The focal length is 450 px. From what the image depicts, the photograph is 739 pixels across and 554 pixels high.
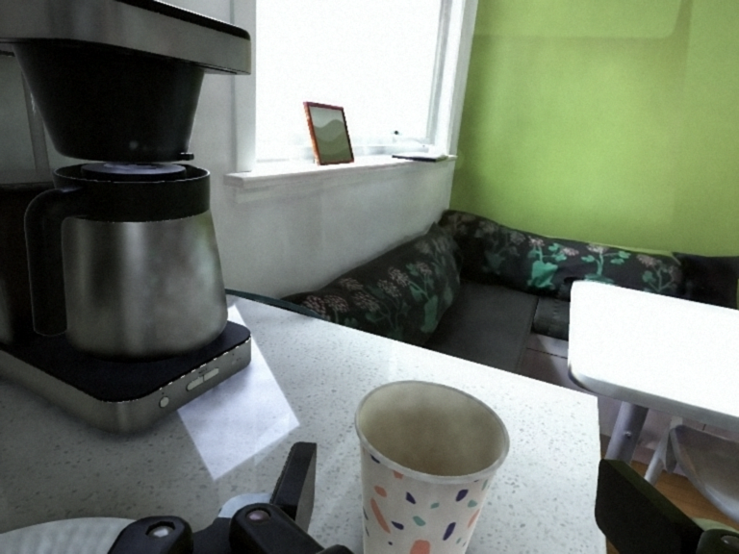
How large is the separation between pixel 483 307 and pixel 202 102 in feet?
4.466

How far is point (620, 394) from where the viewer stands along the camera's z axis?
89.4cm

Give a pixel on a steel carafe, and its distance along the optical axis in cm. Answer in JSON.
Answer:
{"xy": [120, 263], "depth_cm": 38.4}

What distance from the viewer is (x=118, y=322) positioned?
397 mm

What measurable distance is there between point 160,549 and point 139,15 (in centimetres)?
33.8

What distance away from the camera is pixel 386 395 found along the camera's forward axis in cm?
29.4

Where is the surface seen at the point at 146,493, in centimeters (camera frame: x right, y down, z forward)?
(-16.4, 16.0, 33.0)

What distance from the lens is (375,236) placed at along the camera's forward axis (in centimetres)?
153.6

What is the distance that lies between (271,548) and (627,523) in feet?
0.333

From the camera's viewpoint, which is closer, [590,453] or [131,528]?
[131,528]

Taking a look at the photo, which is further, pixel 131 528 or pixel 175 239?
pixel 175 239

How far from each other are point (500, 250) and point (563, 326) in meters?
0.461

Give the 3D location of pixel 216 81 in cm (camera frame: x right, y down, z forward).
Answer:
(-25.6, -32.9, 75.1)

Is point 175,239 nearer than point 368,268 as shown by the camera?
Yes

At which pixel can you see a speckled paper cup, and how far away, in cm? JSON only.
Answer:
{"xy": [411, 427], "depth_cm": 30.6}

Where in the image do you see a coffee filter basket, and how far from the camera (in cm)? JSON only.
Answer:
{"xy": [83, 95], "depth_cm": 33.5}

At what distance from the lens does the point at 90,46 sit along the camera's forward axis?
299mm

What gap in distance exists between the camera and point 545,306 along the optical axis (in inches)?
73.80

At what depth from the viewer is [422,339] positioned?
55.36 inches

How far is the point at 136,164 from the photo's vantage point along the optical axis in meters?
0.440
